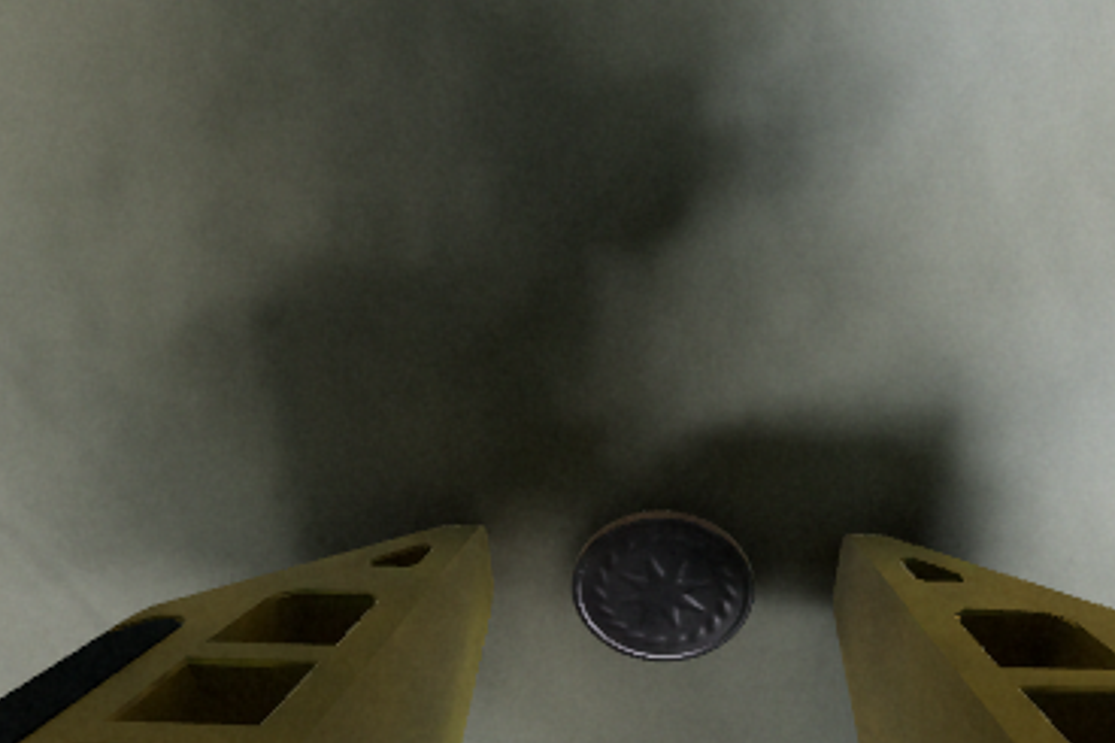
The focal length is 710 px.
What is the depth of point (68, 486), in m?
0.094
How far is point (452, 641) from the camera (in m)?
0.081
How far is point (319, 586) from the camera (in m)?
0.072
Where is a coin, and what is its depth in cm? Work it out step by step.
Pixel: (643, 614)
Edges: (573, 585), (754, 585)
Size in pixels = 754 - 573 = 181 px
Real size ≈ 2.4 cm
Depth = focal length × real size / size in pixels = 710 × 2.4 / 181 = 9.4 cm
